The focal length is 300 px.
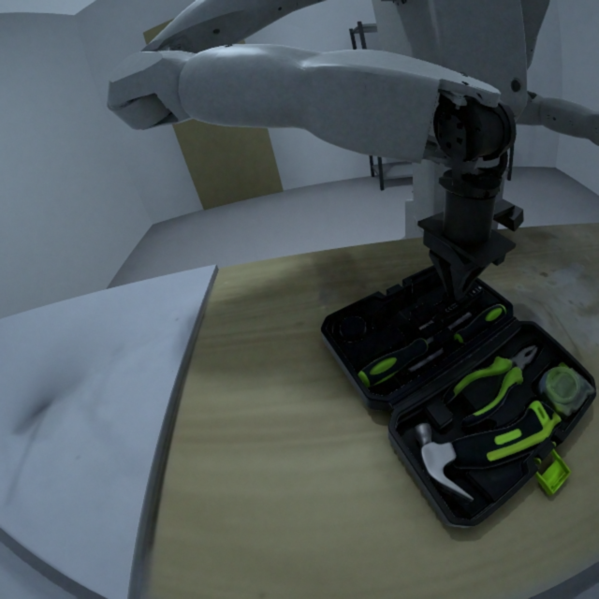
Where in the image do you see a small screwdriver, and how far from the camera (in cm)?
[476, 326], 33.5 cm

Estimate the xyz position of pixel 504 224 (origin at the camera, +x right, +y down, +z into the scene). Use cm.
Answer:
(26.6, -9.8, 31.6)

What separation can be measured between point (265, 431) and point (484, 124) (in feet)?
1.269

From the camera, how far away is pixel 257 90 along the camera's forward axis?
238 mm

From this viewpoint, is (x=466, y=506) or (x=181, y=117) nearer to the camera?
(x=466, y=506)

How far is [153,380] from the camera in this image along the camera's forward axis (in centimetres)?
41.1

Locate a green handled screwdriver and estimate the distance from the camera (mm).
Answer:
(387, 368), 322 mm

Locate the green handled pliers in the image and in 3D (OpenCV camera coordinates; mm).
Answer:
(478, 416), at (189, 124, 259)

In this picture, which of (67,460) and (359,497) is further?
(67,460)

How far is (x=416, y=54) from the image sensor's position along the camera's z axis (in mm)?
412

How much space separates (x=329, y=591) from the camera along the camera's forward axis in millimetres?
181

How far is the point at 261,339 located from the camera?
44.0 cm

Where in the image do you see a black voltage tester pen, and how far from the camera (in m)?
(444, 313), 0.359 m

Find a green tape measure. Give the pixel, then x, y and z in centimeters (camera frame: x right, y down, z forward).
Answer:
(552, 389), at (28.3, 10.1, 23.8)

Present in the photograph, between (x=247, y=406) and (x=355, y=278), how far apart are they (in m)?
0.274

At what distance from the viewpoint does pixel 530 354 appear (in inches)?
11.55

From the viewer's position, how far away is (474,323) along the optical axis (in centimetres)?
33.9

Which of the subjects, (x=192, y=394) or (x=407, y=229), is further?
(x=407, y=229)

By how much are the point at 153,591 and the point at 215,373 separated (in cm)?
31.0

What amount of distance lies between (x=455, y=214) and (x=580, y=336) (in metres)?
0.296

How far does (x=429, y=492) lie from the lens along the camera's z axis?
0.215 metres

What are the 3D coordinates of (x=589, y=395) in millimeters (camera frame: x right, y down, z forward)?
(335, 111, 216)
